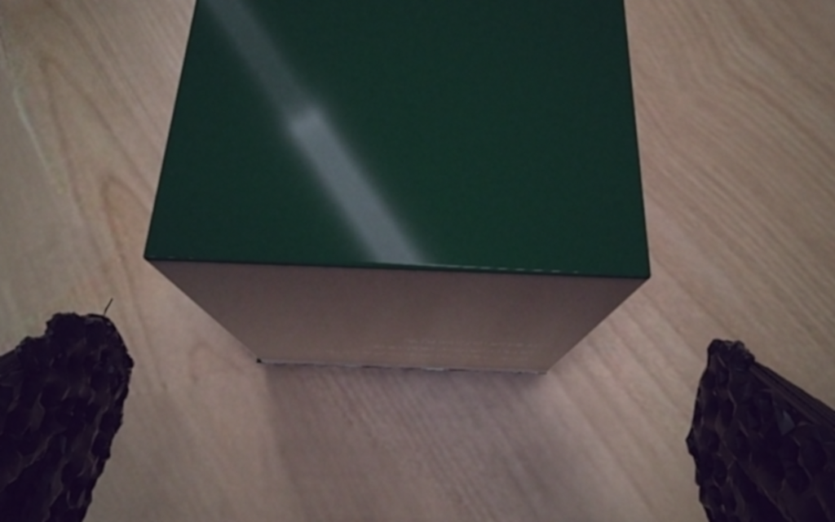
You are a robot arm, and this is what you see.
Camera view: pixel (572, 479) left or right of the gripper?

right

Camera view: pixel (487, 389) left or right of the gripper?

right

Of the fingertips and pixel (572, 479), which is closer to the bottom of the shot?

pixel (572, 479)

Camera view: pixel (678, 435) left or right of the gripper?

right

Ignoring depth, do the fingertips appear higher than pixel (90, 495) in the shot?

yes

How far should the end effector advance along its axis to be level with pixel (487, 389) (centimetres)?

3.7 cm

